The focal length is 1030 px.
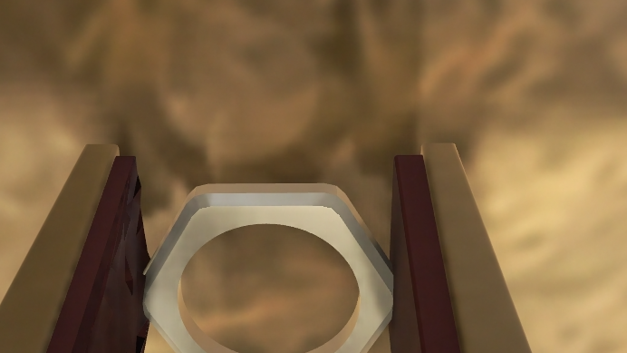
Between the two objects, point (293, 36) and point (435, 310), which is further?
point (293, 36)

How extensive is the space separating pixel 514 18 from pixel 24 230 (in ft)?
0.219

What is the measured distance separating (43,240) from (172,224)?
1.7 cm

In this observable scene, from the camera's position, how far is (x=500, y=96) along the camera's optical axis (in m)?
0.122

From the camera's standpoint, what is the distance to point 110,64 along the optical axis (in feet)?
0.401

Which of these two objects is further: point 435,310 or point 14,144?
point 14,144

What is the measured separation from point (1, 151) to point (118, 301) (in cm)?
4.1

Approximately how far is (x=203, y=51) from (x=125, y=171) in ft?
0.074

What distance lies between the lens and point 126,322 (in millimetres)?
101

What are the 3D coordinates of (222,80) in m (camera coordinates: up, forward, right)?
(0.011, 0.122, -0.011)

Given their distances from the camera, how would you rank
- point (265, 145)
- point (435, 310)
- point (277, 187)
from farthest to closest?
point (265, 145) → point (277, 187) → point (435, 310)

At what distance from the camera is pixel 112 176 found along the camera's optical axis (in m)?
0.104

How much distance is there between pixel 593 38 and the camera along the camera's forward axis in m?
0.118

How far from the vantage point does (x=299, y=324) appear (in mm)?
137

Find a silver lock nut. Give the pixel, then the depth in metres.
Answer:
(165, 269), 0.108 metres

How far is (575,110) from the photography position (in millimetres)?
122

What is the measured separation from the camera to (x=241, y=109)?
4.88 inches

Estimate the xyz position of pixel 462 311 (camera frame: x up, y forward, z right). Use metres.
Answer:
(-0.011, 0.083, 0.012)
